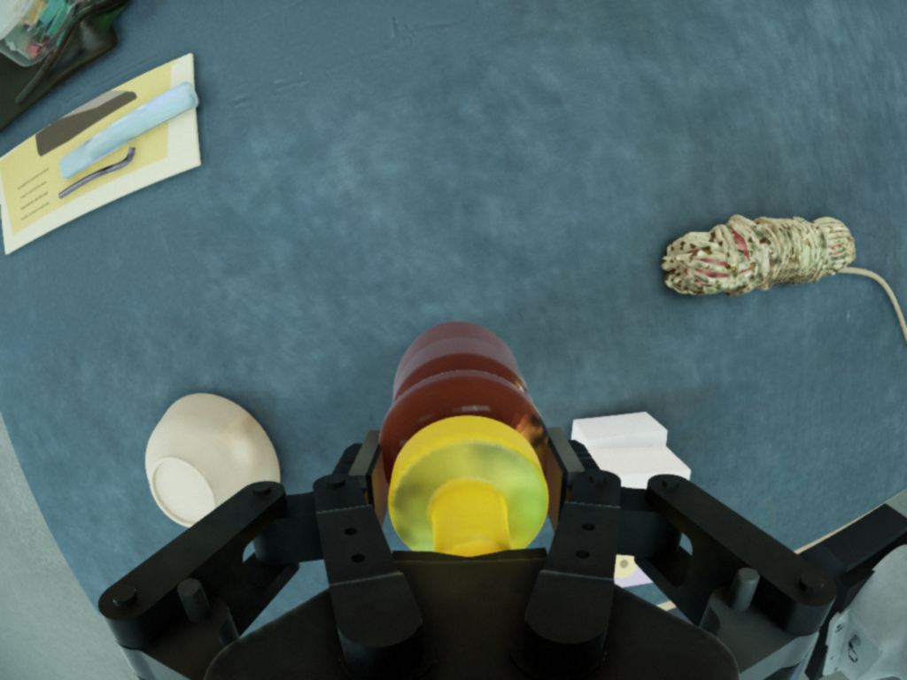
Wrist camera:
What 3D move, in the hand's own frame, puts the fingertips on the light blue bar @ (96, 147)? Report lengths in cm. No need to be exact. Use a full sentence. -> It's 29cm to the left, 17cm up and 14cm forward in the gripper's frame.
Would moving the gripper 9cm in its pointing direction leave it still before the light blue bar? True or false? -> True
